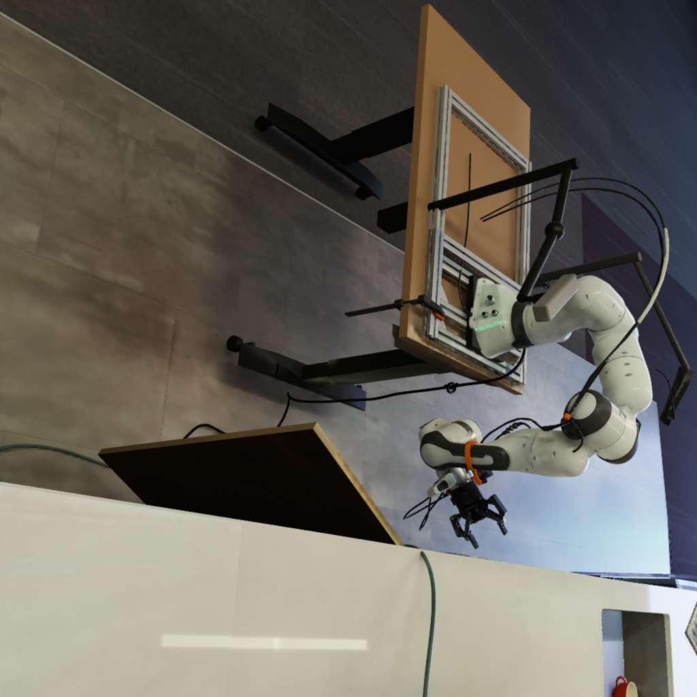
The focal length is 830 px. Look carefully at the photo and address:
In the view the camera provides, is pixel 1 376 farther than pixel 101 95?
No

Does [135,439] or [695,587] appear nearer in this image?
[135,439]

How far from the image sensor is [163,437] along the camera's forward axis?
2.341 meters

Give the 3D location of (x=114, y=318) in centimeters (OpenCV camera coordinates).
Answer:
(-64.5, -8.3, 227.0)

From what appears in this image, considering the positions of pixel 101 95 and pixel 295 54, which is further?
pixel 295 54

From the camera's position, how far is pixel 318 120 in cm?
313.2

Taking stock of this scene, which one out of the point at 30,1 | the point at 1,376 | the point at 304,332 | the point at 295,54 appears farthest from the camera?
the point at 295,54

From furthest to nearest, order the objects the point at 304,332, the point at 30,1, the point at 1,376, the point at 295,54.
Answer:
the point at 295,54, the point at 304,332, the point at 30,1, the point at 1,376

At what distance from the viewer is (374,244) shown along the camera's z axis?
3283mm

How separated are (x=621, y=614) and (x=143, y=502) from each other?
1.781 meters

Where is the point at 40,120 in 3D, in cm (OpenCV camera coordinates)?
(-81.3, -60.1, 218.0)

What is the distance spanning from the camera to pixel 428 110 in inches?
89.15

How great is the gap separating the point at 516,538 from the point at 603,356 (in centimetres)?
208.6

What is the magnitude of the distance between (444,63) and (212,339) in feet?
3.486

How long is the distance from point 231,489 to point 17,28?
1.334m

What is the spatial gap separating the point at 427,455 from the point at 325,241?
3.957ft

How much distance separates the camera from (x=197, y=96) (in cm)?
265.1

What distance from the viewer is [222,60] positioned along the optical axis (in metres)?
2.767

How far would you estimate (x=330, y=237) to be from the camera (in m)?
3.069

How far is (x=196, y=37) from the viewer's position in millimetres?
2688

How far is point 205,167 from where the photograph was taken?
103.22 inches

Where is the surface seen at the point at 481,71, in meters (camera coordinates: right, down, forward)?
(0.409, -0.853, 2.539)

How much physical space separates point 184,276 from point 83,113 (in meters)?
0.535
